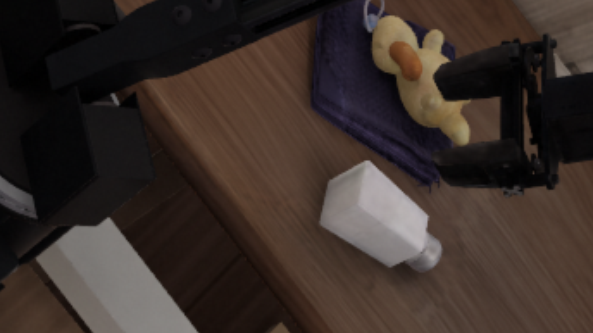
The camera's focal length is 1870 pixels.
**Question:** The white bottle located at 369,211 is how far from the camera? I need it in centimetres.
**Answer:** It's roughly 105.0 centimeters from the lens.

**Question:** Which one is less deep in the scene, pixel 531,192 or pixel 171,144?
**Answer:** Pixel 171,144 is in front.

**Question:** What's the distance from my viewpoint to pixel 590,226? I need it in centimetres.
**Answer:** Roughly 123.7 centimeters.

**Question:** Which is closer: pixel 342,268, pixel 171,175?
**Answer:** Pixel 342,268 is closest.

